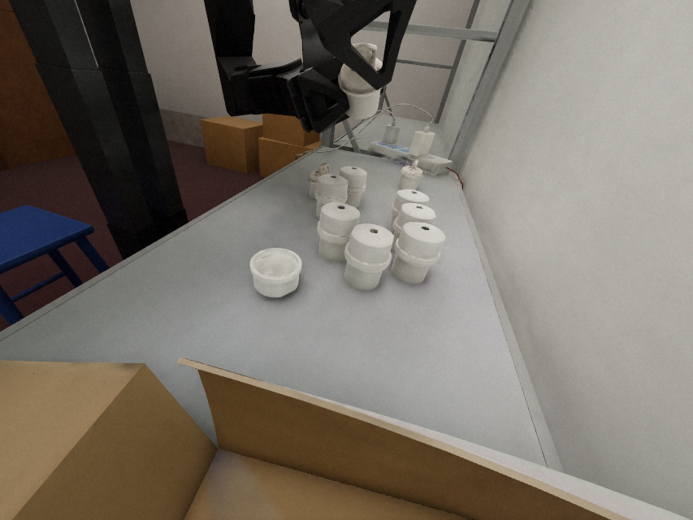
**Which one is closer to the lens, the white lamp holder @ column 418, row 240 or point column 332, row 7, in this image?**
point column 332, row 7

**Is point column 24, row 221 nearer to the camera than point column 353, row 387, or the other way round?**
point column 353, row 387

**Estimate how far from the lens the white charger plug @ column 416, row 149 is. I need it in cm. Round it. Say it as you would aloud.**
sixty-nine centimetres

**Is point column 186, row 347 nearer to the point the photo was taken from than point column 376, row 254? Yes or no?**
yes

